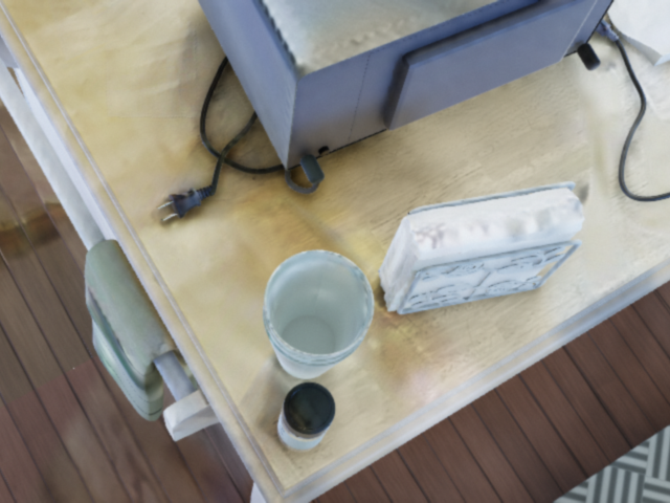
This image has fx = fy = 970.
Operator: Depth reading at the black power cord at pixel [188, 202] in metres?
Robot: The black power cord at pixel [188, 202] sits about 0.952 metres away.
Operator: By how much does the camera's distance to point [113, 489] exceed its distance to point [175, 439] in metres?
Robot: By about 0.720 metres.
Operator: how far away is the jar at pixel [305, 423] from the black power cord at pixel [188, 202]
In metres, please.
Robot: About 0.269 metres.
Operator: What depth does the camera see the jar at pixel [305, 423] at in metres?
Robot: 0.804 metres or so.
